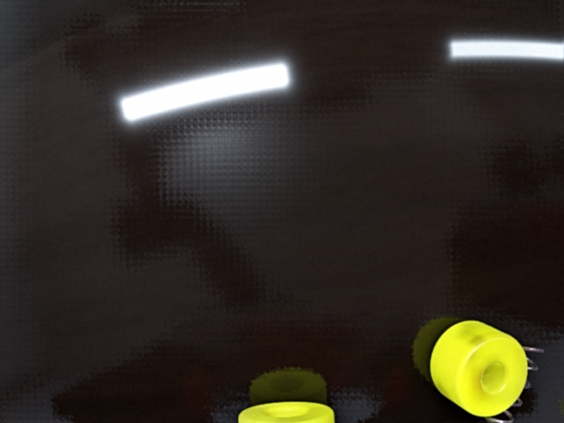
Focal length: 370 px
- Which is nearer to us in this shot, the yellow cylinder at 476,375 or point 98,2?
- the yellow cylinder at 476,375
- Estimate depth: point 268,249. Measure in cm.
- about 6.7 centimeters
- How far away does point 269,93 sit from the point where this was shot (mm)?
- about 72 millimeters
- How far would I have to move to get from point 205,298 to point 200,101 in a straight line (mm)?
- about 38 millimeters
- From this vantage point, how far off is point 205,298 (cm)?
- about 6.6 centimeters
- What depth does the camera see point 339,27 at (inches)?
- about 2.9 inches
